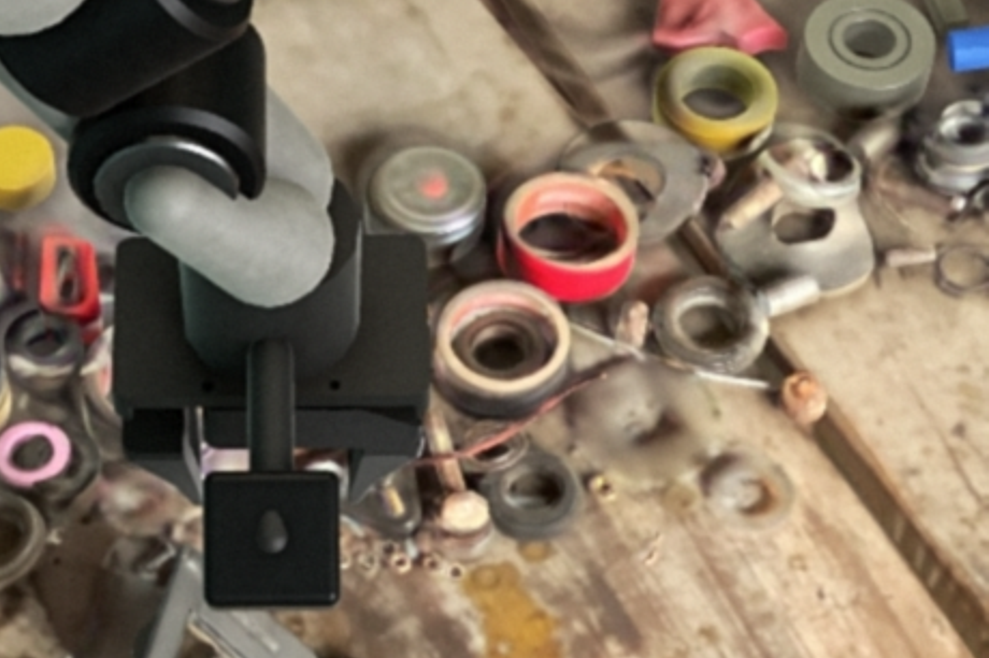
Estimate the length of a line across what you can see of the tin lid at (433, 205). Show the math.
Actual size ≈ 4.5 cm
Edge pixels: (365, 205), (485, 205)
Apparent size = 485 − 365 = 120 px
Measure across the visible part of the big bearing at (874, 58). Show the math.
Actual size ≈ 5.2 cm
Edge pixels: (802, 40), (930, 72)
Apparent size = √((930 − 802)² + (72 − 40)²) = 132 px
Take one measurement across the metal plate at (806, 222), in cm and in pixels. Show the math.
Actual size ≈ 5.6 cm
Edge pixels: (718, 238), (859, 214)
Apparent size = √((859 − 718)² + (238 − 214)²) = 143 px
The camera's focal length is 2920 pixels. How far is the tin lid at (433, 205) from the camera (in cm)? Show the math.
Distance from the camera = focal length × actual size / apparent size = 2920 × 4.5 / 120 = 109.5 cm
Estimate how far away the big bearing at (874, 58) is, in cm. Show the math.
Distance from the camera = focal length × actual size / apparent size = 2920 × 5.2 / 132 = 115.0 cm
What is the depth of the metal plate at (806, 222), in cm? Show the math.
Distance from the camera = focal length × actual size / apparent size = 2920 × 5.6 / 143 = 114.3 cm
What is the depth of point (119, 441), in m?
1.055
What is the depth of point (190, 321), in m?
0.924
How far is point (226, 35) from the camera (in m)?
0.795
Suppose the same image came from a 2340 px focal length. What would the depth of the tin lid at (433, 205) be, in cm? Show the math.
Distance from the camera = focal length × actual size / apparent size = 2340 × 4.5 / 120 = 87.8 cm
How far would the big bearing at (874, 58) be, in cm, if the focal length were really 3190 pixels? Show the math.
Distance from the camera = focal length × actual size / apparent size = 3190 × 5.2 / 132 = 125.7 cm
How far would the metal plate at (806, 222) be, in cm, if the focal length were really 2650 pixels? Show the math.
Distance from the camera = focal length × actual size / apparent size = 2650 × 5.6 / 143 = 103.8 cm
